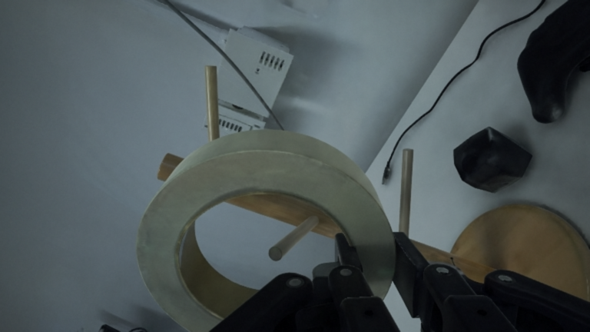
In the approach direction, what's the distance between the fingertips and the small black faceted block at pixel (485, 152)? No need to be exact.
20 centimetres
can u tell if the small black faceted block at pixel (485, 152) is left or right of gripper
right
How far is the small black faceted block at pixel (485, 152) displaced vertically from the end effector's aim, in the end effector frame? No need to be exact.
2 centimetres up
